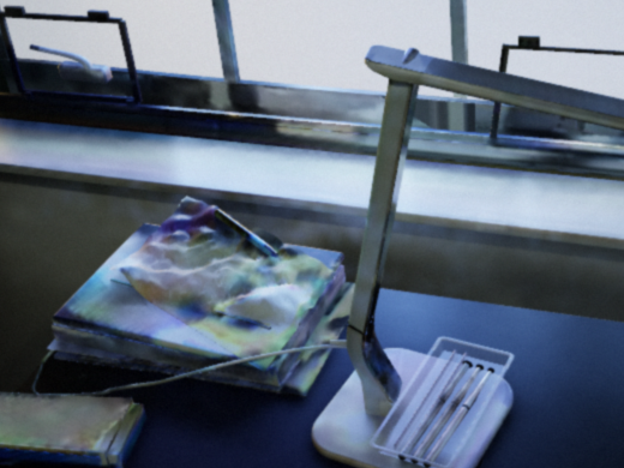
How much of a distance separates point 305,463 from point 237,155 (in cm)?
59.7

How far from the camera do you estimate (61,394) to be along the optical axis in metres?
1.194

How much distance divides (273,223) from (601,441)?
1.993 ft

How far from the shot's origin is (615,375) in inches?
45.00

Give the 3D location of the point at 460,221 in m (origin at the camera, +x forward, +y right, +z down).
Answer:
(1.348, 0.188, -0.016)

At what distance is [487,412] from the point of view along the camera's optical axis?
1100mm

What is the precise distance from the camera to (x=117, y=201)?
1603 millimetres

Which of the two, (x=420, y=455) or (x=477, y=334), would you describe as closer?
(x=420, y=455)

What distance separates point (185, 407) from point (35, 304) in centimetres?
72.1

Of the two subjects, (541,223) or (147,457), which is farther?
(541,223)

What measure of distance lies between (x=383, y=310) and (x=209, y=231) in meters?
0.252

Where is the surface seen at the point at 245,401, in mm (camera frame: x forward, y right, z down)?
(1174, -74, 185)

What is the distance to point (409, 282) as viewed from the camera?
4.822 ft

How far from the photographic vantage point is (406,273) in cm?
146.3

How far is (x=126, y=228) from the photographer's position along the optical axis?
1628mm

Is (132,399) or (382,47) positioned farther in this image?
(132,399)

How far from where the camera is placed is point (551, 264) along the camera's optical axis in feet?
4.468
